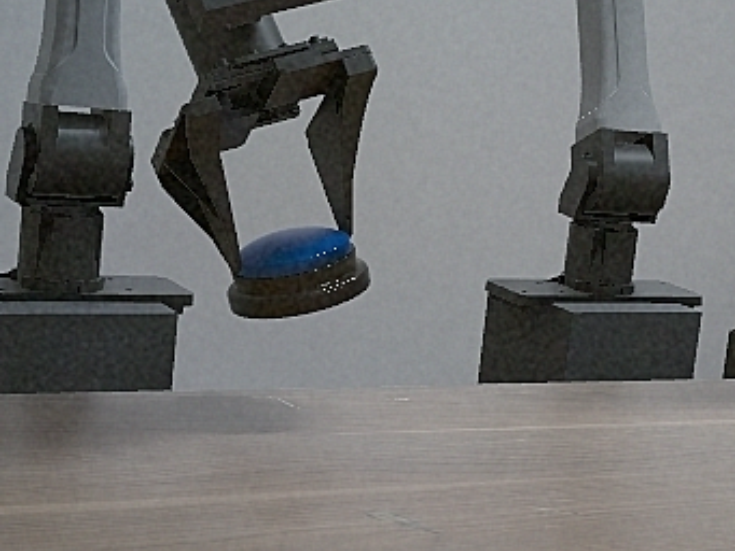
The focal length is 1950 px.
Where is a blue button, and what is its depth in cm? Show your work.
Location: (309, 270)
Opposite edges: (231, 284), (361, 258)
Size in pixels = √((361 - 231)² + (284 - 258)²) = 133 px
Physical size ≈ 8.2 cm
Depth = focal length × physical size / size in pixels = 1950 × 8.2 / 133 = 120.2 cm
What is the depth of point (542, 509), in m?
1.078
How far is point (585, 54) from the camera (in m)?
1.749
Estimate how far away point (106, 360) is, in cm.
145.2
